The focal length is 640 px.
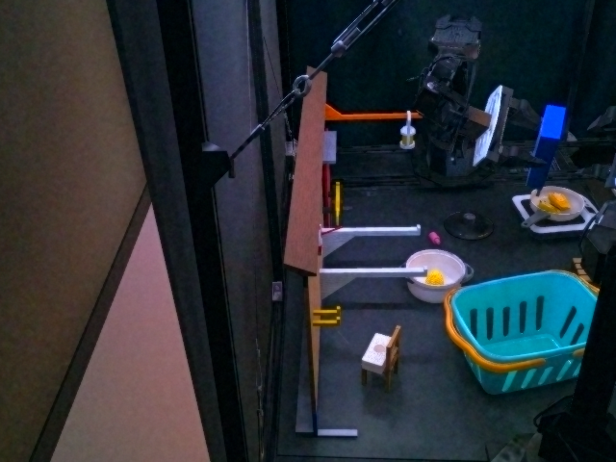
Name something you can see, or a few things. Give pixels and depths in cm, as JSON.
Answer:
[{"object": "lantern", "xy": [407, 130], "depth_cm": 131.4}, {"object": "chair", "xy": [391, 361], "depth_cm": 107.1}, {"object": "teal basket", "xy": [555, 358], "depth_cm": 102.1}]

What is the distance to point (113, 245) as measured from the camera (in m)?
2.545

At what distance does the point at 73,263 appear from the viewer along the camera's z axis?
2154mm

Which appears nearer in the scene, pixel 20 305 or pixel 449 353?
pixel 449 353

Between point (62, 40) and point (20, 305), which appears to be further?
point (62, 40)

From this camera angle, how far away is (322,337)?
1220mm

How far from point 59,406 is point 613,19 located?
193.9cm

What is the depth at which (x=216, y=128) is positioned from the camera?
0.697 metres

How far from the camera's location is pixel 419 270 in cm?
114.8

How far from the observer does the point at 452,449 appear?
1006 millimetres

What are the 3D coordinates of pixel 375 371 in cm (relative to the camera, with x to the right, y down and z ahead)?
(11.4, 23.5, 107.0)

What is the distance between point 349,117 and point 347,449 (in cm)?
65.3

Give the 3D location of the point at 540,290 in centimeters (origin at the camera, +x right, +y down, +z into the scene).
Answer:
(42.0, 10.7, 115.5)

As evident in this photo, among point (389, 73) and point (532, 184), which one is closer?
point (532, 184)

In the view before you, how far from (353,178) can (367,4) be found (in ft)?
1.415

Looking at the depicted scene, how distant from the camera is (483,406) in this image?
3.512 ft

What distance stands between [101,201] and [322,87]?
55.03 inches

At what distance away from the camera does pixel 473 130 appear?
1.107m
